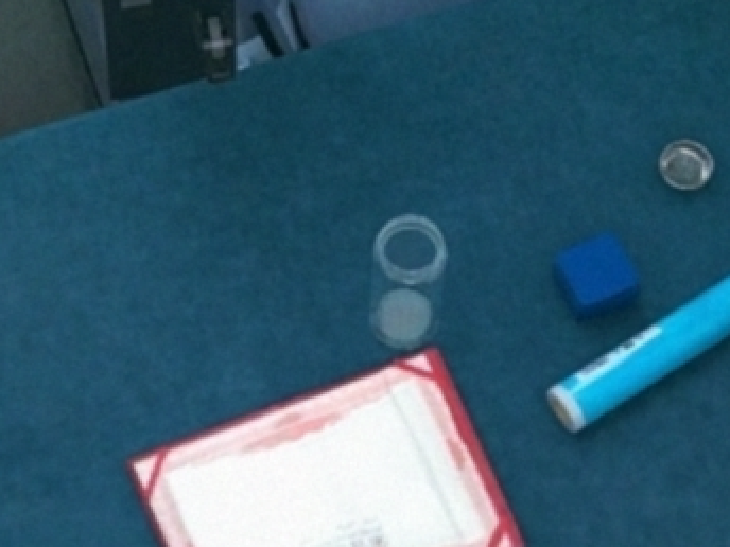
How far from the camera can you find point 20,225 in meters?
3.472

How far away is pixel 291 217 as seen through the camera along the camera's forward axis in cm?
348.3

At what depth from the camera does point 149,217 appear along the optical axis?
3.479m

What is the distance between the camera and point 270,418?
3391 mm

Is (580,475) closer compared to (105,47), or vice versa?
(580,475)

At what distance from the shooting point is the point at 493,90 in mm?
3543

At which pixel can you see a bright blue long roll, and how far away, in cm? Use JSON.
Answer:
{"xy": [571, 399], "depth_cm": 336.4}

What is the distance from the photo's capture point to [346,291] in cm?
345.3

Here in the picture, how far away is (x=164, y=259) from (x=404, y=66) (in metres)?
0.316

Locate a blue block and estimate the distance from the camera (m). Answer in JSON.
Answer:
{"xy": [607, 287], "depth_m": 3.399}

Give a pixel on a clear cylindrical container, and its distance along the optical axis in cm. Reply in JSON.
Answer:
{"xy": [406, 240], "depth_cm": 333.3}

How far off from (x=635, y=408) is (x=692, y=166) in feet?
0.861

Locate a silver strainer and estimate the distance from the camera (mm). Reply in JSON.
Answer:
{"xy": [678, 160], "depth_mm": 3516}

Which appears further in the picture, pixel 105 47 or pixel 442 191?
pixel 105 47

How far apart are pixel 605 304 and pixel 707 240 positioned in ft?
0.464

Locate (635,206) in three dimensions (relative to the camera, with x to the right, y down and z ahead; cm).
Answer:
(26.4, -6.5, 349.7)

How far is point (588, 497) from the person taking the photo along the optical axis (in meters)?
3.376

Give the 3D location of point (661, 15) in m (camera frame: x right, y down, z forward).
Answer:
(0.296, -0.258, 3.580)

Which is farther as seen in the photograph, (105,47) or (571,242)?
(105,47)

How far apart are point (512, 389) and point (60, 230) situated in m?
0.467

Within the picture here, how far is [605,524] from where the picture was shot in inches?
132.50
